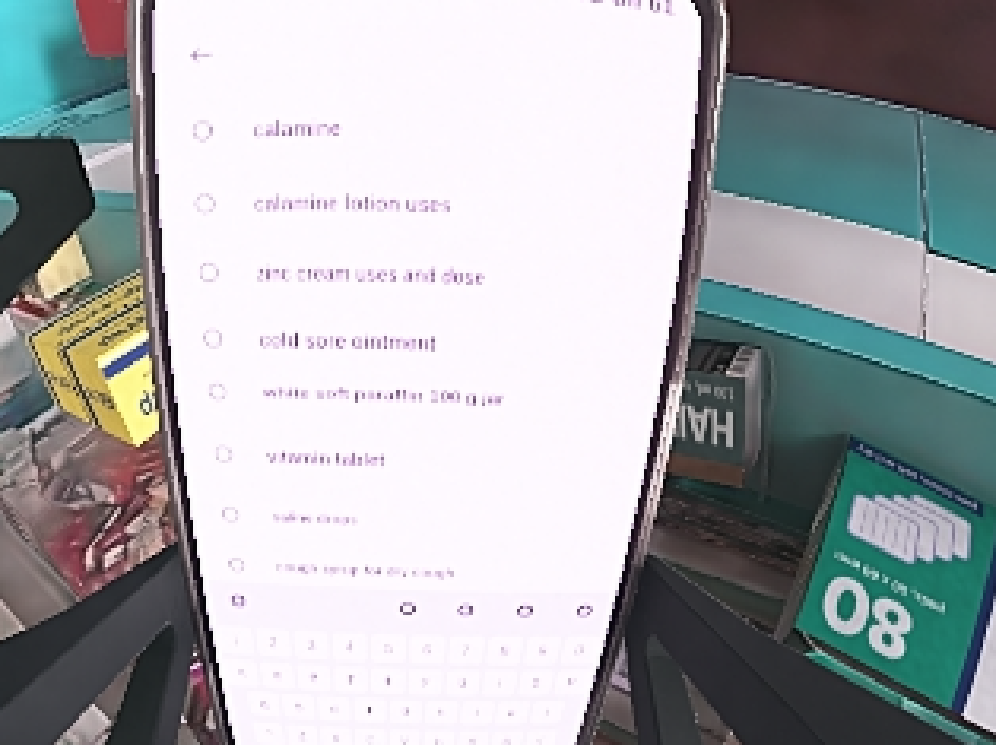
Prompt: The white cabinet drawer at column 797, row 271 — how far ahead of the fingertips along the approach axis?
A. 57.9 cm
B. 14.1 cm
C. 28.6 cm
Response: C

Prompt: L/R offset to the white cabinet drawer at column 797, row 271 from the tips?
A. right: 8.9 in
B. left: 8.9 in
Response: A

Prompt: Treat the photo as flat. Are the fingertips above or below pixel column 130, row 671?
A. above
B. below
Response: A

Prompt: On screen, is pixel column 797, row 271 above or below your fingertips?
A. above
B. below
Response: A

